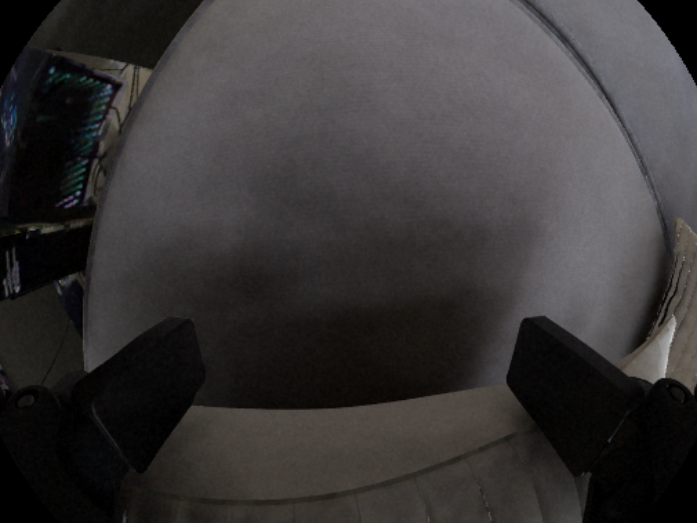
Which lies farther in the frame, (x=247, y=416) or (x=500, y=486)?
(x=247, y=416)

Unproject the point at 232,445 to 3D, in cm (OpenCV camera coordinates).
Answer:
(-3.0, 4.8, 5.4)

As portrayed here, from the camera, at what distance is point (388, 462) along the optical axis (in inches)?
1.80

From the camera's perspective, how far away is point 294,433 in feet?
0.206

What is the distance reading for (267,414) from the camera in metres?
0.079

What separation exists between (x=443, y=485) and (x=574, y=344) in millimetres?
39

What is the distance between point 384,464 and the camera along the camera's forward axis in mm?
45

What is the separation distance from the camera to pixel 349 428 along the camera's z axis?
0.214 feet

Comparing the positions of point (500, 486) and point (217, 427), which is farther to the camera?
point (217, 427)

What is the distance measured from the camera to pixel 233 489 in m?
0.037

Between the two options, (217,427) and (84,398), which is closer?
(84,398)

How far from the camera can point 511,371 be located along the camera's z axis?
0.059m

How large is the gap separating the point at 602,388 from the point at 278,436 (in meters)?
0.076

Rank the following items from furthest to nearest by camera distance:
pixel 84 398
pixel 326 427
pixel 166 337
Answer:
pixel 326 427 > pixel 166 337 > pixel 84 398

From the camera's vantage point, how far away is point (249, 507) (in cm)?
3.3

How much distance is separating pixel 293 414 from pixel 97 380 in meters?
0.065

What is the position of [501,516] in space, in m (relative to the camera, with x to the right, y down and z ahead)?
(0.030, 0.051, 0.030)

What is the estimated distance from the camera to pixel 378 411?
77 millimetres

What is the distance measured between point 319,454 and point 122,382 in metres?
0.046

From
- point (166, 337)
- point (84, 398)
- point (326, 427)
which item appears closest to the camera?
point (84, 398)

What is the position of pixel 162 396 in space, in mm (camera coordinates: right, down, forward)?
(-41, 30, 44)

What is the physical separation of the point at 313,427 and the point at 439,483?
0.134 feet
